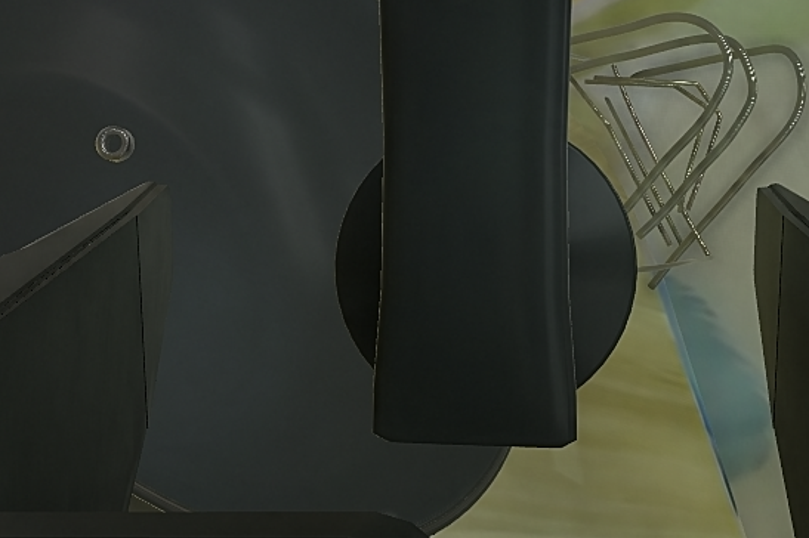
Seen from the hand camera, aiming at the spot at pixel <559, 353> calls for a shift down.
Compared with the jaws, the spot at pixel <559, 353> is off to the right.
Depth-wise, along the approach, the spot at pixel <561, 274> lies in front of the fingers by 6 centimeters.
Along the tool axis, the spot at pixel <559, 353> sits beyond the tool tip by 6 centimeters.
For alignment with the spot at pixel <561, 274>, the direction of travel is right.
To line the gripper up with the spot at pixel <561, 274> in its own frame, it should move 2 centimeters right and 2 centimeters down.
